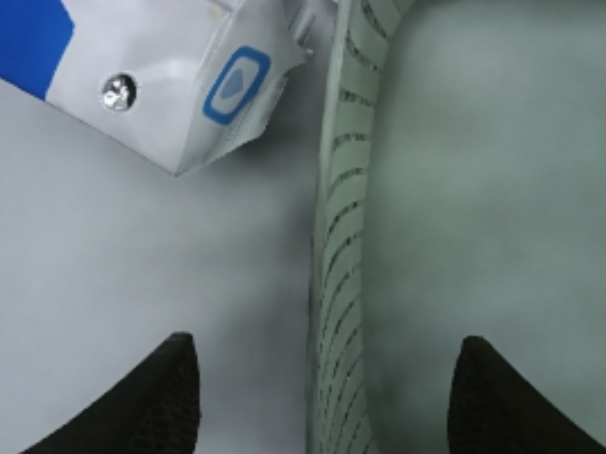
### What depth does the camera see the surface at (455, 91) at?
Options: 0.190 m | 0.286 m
0.190 m

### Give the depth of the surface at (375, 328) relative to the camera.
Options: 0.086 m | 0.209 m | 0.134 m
0.209 m

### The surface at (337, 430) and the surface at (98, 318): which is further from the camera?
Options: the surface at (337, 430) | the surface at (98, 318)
the surface at (98, 318)

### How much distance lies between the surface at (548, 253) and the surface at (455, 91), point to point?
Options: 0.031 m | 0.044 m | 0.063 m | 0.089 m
0.063 m

